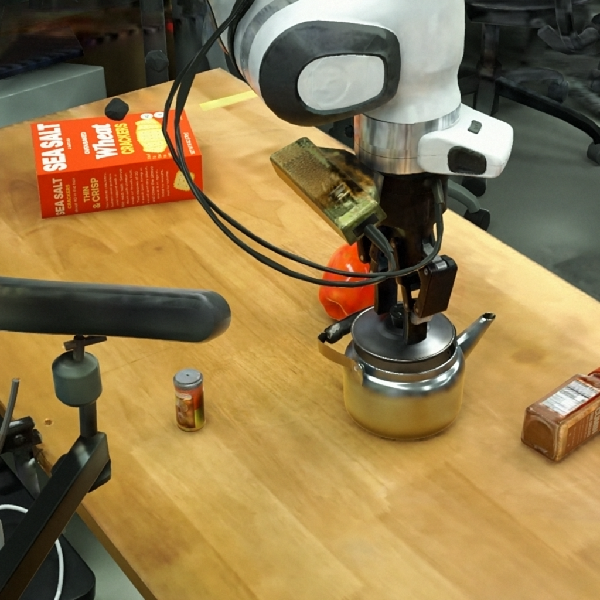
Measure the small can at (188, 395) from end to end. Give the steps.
Physical size ≈ 6.1 cm
Edge pixels: (187, 368), (190, 432)
Apparent size = √((190 - 187)² + (432 - 368)²) = 64 px
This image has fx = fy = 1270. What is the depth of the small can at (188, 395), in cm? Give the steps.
Distance = focal length × physical size / apparent size = 1270 × 6.1 / 64 = 121.0 cm
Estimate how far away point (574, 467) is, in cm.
113.1
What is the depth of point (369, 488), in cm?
111.2
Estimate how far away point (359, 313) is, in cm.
122.7
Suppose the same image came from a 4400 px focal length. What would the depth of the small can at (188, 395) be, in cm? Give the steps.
Distance = focal length × physical size / apparent size = 4400 × 6.1 / 64 = 419.4 cm
